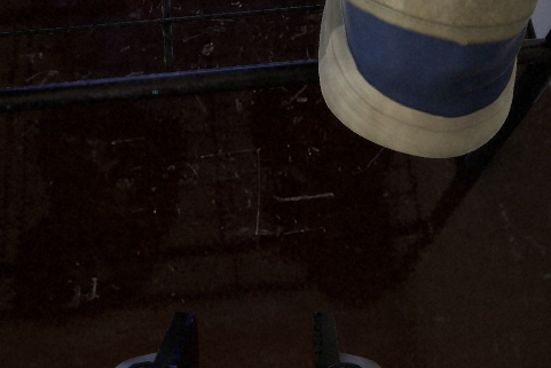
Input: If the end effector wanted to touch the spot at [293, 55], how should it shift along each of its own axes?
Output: Go 13mm right, 89mm up and 304mm forward.
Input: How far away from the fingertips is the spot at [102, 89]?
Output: Around 159mm to the spot at [102, 89].
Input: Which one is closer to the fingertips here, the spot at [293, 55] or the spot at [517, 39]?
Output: Closest is the spot at [517, 39].
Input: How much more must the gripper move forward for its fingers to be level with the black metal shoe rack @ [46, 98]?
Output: Estimated 112mm.
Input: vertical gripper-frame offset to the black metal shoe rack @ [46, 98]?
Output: Move 72mm up.
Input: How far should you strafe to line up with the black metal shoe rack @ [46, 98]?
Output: It comes to 108mm left.
